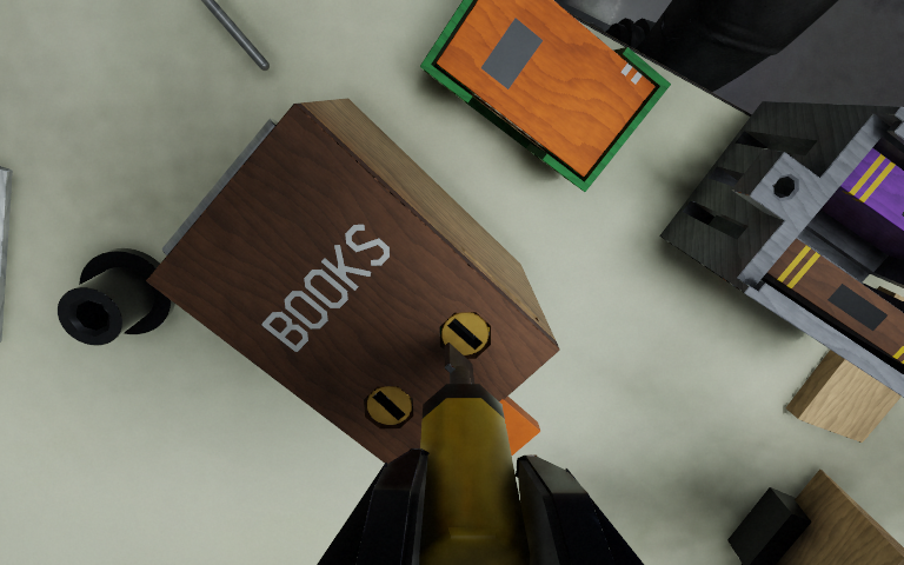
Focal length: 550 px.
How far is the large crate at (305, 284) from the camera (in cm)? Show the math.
True size: about 13.5 cm
Edge pixels: (225, 171), (540, 432)
Size in the image = sqrt((540 - 225)^2 + (432 - 171)^2) = 409 px
Distance = focal length * true size / size in the image = 550 * 13.5 / 409 = 18.2 cm
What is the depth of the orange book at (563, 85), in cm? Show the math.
True size: about 7.2 cm
Edge pixels: (469, 13), (621, 130)
Size in the image = sqrt((621 - 469)^2 + (130 - 13)^2) = 192 px
Distance = focal length * true size / size in the image = 550 * 7.2 / 192 = 20.6 cm
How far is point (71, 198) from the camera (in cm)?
26.1
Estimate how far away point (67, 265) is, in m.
0.27
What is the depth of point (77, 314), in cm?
24.6
